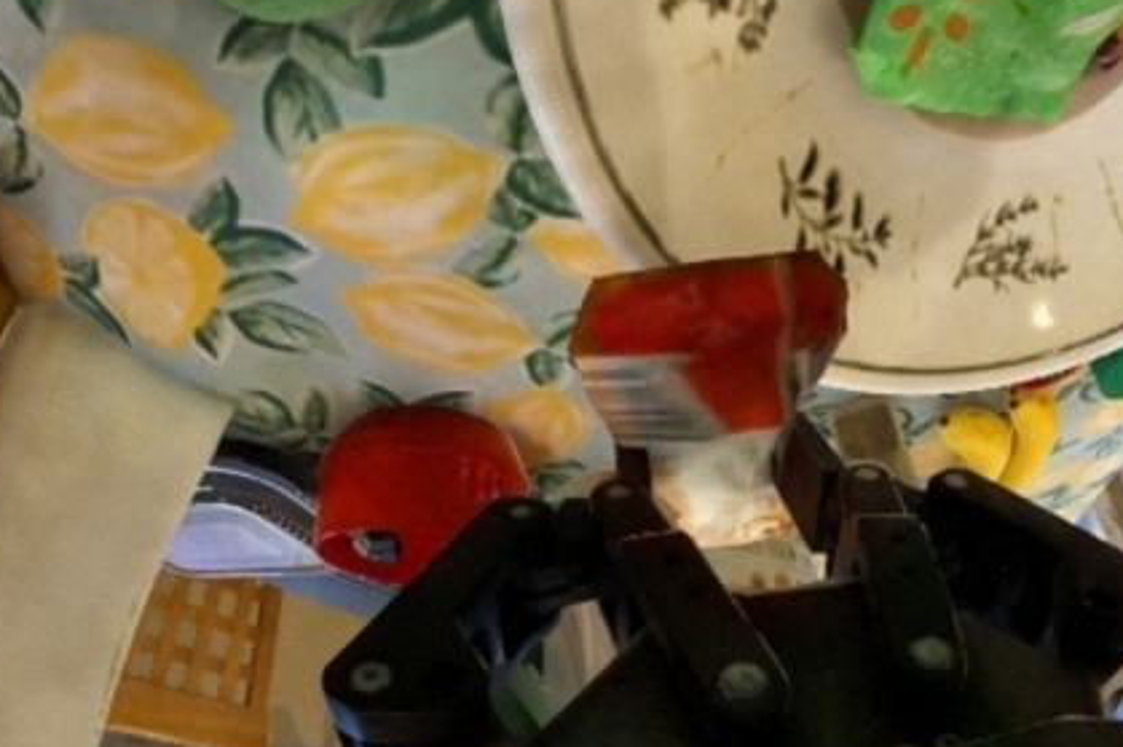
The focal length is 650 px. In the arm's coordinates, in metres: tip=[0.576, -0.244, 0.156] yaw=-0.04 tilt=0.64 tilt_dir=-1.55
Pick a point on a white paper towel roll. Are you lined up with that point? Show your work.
White paper towel roll: pixel (103, 424)
Where the gripper would land if lowered vertically: (655, 186)
Offset right in the image ≈ -0.247 m
Offset up in the image ≈ -0.050 m
Image right, in the arm's axes = (cos(yaw), sin(yaw)) = (cos(-0.04), sin(-0.04)) = (0.999, -0.040)
Image up, in the arm's axes = (-sin(yaw), cos(yaw)) = (0.040, 0.999)
Move = offset right * image right + offset up * image up = -0.247 * (0.999, -0.040) + (-0.050) * (0.040, 0.999) = (-0.249, -0.040) m
Target = tip + move = (0.576, -0.244) + (-0.249, -0.040) = (0.327, -0.284) m
Length of the move = sqrt((-0.249)^2 + (-0.040)^2) = 0.252 m
Lined up (within 0.02 m)? 0.252 >= 0.02, so no
